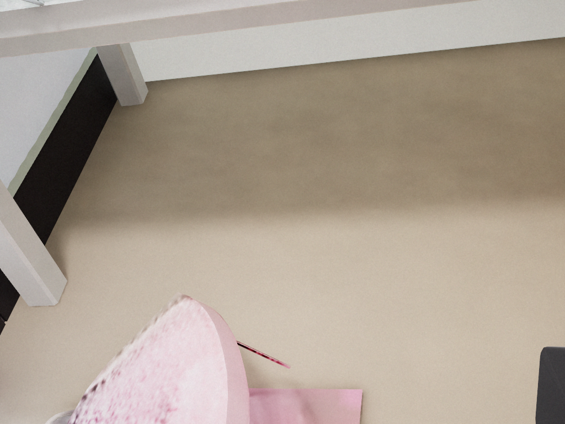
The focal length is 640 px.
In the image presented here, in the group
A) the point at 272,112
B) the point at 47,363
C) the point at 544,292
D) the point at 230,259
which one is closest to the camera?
the point at 544,292

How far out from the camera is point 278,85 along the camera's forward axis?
1.240 m

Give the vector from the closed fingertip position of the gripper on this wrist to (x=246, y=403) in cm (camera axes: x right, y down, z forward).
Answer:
(-2.3, 13.9, 45.5)

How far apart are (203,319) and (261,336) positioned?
0.214 meters

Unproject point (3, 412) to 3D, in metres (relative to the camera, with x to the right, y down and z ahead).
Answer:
(-0.357, 0.257, 0.820)

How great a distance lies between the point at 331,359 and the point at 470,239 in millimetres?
262

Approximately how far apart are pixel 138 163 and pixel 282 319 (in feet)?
1.505

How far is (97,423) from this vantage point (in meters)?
0.662

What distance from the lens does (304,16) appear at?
0.601 m

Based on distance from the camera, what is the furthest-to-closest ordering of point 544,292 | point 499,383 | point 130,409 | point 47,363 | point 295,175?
point 295,175 > point 47,363 > point 544,292 > point 499,383 > point 130,409

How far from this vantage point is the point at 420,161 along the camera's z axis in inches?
39.81

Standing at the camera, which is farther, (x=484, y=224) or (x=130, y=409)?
(x=484, y=224)

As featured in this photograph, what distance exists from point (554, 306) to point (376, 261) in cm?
23.2

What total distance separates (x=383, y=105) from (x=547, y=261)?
428 millimetres

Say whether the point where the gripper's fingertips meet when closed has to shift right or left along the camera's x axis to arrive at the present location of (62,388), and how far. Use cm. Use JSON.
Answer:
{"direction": "left", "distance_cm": 27.7}

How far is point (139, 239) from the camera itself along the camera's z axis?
1003 mm

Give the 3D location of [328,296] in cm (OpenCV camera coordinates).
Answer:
(6.1, 11.3, 85.6)

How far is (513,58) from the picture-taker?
1.161 meters

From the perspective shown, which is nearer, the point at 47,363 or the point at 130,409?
the point at 130,409

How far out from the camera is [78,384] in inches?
32.67

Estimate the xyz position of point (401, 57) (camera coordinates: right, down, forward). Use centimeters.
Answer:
(23.0, -29.8, 123.1)

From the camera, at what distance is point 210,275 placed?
0.922m

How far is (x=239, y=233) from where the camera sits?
3.190 feet

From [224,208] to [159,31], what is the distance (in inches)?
16.83

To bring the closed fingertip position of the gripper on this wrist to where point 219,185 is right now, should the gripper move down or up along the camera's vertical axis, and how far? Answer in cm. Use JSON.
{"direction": "up", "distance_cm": 7.2}

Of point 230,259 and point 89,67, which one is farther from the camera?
point 89,67

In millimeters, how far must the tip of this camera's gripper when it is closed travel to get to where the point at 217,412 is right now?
460
